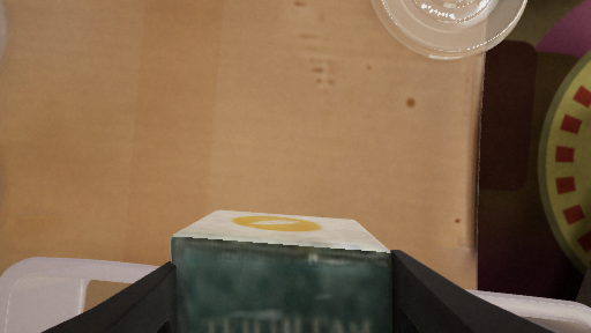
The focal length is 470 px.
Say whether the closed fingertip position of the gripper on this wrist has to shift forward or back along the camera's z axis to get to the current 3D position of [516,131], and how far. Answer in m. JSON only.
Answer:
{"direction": "forward", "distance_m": 0.447}

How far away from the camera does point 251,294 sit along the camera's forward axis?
10.9 cm

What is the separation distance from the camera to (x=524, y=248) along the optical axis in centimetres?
56.5

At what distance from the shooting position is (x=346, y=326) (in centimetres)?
10.9

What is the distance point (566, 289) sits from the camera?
1.856 ft

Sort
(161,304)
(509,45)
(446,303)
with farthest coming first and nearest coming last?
(509,45), (161,304), (446,303)

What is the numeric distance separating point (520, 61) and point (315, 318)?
1.802ft

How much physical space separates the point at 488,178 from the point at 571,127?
11.7cm

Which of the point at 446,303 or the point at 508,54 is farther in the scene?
the point at 508,54

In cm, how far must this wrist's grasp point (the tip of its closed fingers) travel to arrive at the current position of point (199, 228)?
2.5

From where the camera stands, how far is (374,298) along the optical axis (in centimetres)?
10.9

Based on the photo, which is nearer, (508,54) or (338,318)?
(338,318)

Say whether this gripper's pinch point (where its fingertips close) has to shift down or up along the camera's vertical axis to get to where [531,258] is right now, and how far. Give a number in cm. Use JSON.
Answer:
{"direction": "down", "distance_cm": 8.3}

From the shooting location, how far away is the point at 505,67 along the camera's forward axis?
0.563m

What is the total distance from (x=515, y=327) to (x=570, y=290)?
0.596 metres

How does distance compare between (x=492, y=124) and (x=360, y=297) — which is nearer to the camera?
(x=360, y=297)

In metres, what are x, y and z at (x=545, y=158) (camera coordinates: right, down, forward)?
(0.299, -0.009, 0.564)

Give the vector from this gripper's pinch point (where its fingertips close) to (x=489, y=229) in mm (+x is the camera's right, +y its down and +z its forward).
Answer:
(236, 48, 447)

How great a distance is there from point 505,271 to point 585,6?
331mm

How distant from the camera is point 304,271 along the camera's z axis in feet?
0.357

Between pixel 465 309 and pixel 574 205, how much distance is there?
0.581 m

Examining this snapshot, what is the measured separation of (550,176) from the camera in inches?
22.23

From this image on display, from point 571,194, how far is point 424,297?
1.874 ft

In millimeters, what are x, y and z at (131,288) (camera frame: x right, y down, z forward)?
(-32, 24, 92)

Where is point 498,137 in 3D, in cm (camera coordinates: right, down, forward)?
(24.2, -3.5, 56.4)

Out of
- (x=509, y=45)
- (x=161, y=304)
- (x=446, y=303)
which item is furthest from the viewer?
(x=509, y=45)

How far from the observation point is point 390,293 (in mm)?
109
